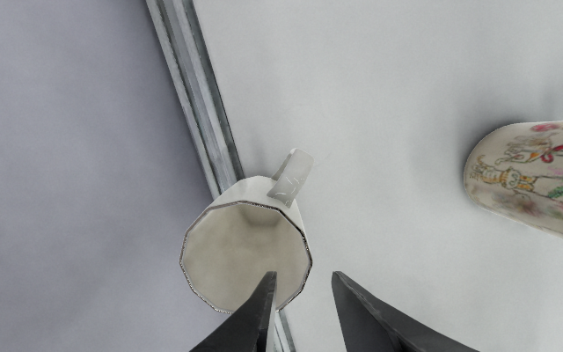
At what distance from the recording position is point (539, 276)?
0.256 meters

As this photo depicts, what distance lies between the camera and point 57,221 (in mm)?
106

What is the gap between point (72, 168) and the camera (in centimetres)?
11.9

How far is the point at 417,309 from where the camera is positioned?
0.267 meters

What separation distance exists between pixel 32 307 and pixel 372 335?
0.145 metres

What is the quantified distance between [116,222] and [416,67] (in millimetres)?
302

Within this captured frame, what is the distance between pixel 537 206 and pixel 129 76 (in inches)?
14.76

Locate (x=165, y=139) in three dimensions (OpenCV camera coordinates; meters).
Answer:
(-0.129, -0.041, 0.219)

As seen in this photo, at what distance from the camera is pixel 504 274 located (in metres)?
0.255

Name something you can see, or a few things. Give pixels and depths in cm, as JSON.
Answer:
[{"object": "cream cup", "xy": [221, 271], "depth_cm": 15.7}]

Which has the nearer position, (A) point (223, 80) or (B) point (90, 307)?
(B) point (90, 307)

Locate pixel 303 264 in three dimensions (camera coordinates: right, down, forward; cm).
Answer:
(1.5, 6.0, 13.5)

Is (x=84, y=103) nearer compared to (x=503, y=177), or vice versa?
(x=84, y=103)

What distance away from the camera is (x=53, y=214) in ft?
0.343

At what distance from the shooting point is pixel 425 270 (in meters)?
0.254

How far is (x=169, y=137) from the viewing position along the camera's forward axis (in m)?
0.227

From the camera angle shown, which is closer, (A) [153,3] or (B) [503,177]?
(B) [503,177]

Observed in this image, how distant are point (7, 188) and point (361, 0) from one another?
11.37 inches
